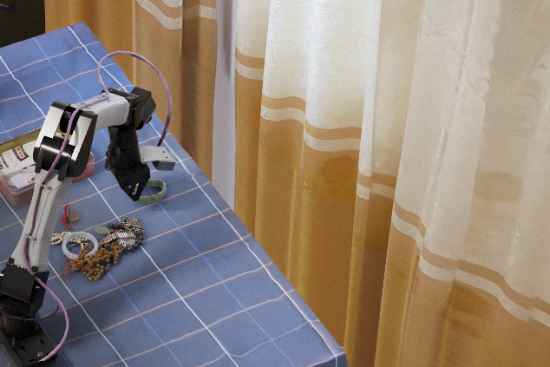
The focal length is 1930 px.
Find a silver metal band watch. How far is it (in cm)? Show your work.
Location: (129, 240)
Edges: (99, 241), (137, 238)
Size in the image = √((137 - 99)² + (241 - 238)²) = 38 px
True size ≈ 8.1 cm
Distance from the camera = focal length · true size / size in the image = 1930 · 8.1 / 38 = 411.4 cm
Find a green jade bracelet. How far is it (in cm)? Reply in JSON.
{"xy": [146, 199], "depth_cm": 414.1}
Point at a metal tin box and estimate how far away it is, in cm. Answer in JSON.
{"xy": [6, 147], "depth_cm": 423.4}
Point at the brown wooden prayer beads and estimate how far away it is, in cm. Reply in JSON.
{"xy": [108, 254], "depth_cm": 401.0}
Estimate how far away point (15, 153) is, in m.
4.252
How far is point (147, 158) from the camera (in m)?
4.029
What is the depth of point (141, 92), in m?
4.005
